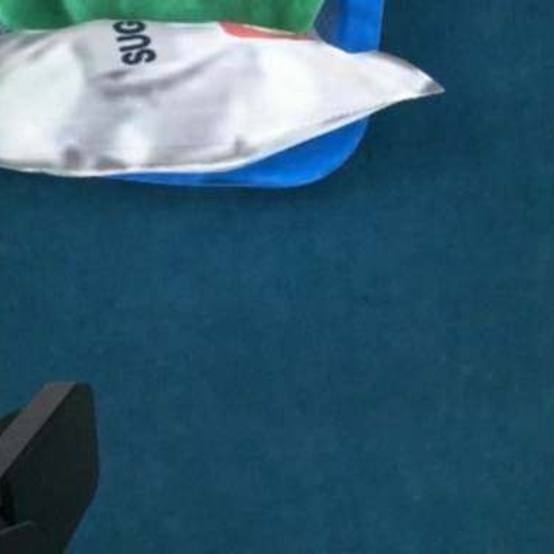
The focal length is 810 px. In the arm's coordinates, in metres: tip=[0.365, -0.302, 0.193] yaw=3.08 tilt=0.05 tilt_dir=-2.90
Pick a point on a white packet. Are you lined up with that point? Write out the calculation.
White packet: pixel (152, 123)
Going straight down, the gripper lands at: (309, 194)
Error right in the image ≈ -0.056 m
Error up in the image ≈ 0.046 m
Image right, in the arm's axes = (cos(yaw), sin(yaw)) = (cos(3.08), sin(3.08)) = (-0.998, 0.062)
Image up, in the arm's axes = (-sin(yaw), cos(yaw)) = (-0.062, -0.998)
Move = error right * image right + error up * image up = -0.056 * (-0.998, 0.062) + 0.046 * (-0.062, -0.998) = (0.053, -0.049) m
Target = tip + move = (0.365, -0.302) + (0.053, -0.049) = (0.418, -0.351) m
Length of the move = sqrt(0.053^2 + (-0.049)^2) = 0.072 m
Lined up (within 0.02 m)? 0.072 >= 0.02, so no
